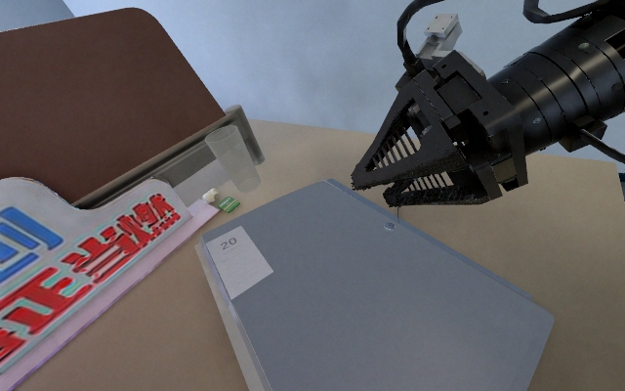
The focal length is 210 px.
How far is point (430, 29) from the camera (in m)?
0.173
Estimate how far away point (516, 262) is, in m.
0.240
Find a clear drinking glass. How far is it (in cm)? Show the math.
Location: (248, 177)
Edges: (218, 129), (249, 191)
Apparent size = sqrt((249 - 218)^2 + (191 - 129)^2) = 69 px
Real size ≈ 13.6 cm
Distance from the camera = focal length * real size / apparent size = 210 * 13.6 / 69 = 41.4 cm
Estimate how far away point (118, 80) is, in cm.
30.6
